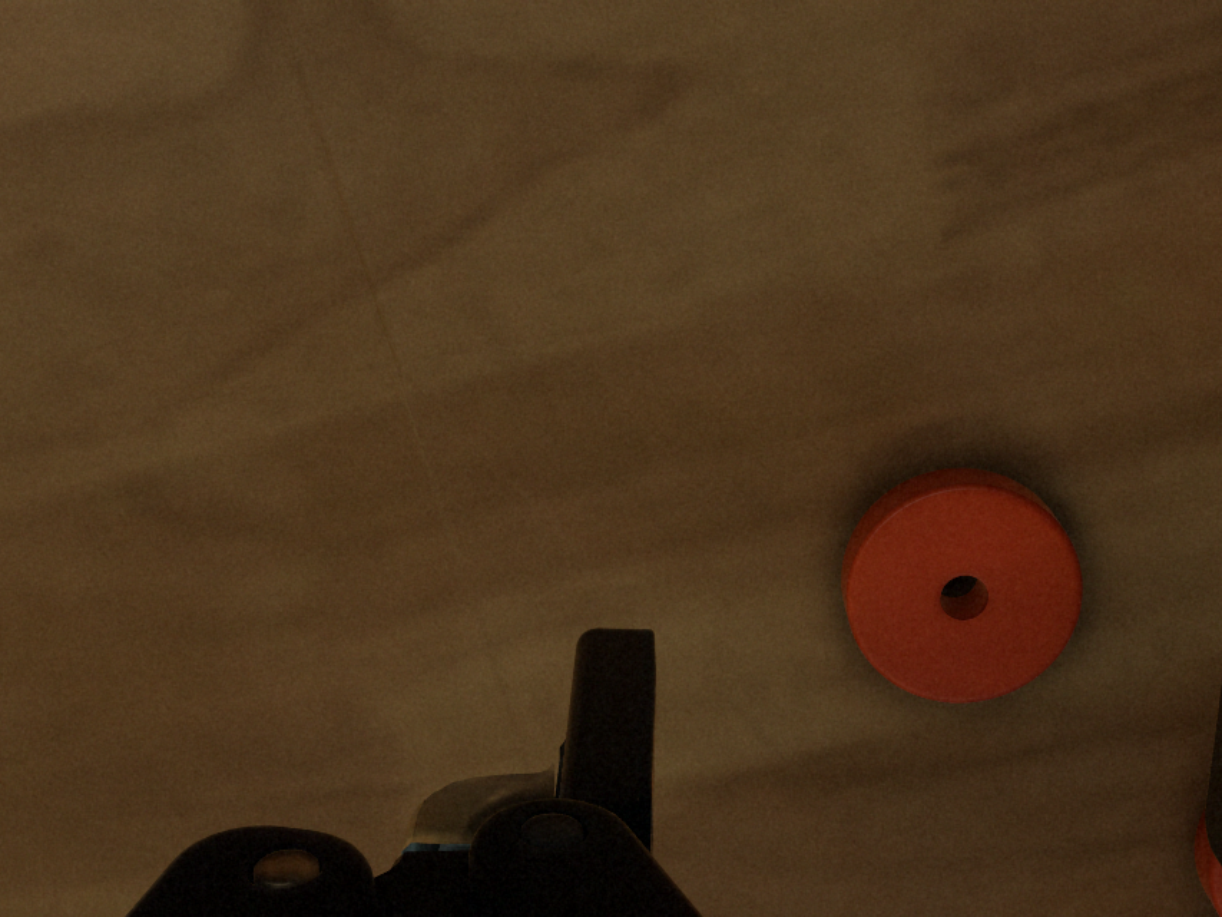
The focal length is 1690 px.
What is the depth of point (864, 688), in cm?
28.1
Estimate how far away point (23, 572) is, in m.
0.282
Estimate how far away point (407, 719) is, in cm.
28.6
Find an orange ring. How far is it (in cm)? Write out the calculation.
Location: (896, 626)
Edges: (894, 487), (1025, 684)
Size in the image = sqrt((1025 - 894)**2 + (684 - 487)**2) = 237 px
Actual size ~ 3.8 cm
Distance from the camera = focal length * actual size / size in the image = 1690 * 3.8 / 237 = 27.1 cm
